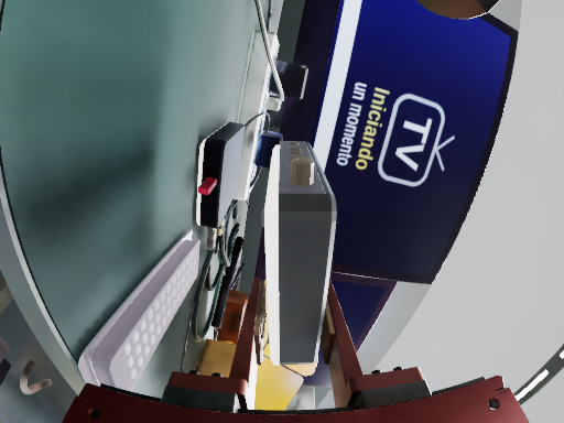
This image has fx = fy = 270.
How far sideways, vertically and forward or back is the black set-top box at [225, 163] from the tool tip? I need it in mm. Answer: Left 64 millimetres, up 39 millimetres and forward 158 millimetres
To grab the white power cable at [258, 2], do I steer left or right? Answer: Left
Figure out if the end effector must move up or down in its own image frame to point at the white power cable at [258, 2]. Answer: Up
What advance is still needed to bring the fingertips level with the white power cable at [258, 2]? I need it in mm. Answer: 246 millimetres
